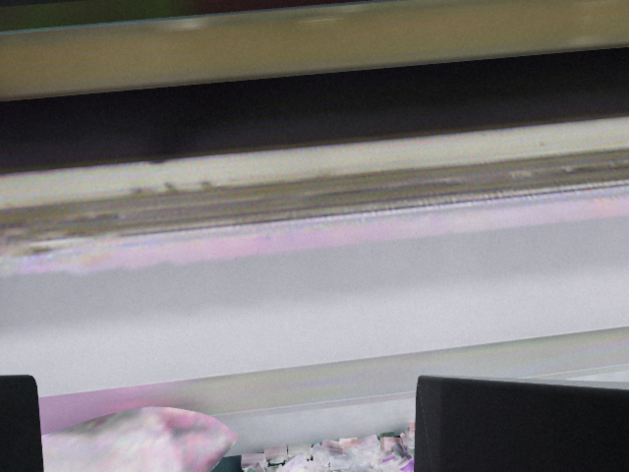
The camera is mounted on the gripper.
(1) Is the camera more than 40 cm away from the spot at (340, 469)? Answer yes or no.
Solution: No
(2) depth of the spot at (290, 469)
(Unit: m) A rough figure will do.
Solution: That's 0.29 m.
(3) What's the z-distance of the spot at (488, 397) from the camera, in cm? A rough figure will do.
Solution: Approximately 5 cm.
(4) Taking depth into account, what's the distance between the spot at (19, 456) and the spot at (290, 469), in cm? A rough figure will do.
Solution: ~22 cm
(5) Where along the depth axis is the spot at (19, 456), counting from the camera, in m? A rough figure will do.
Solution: Close to 0.08 m.
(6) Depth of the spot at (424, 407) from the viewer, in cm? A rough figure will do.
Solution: Around 8 cm.
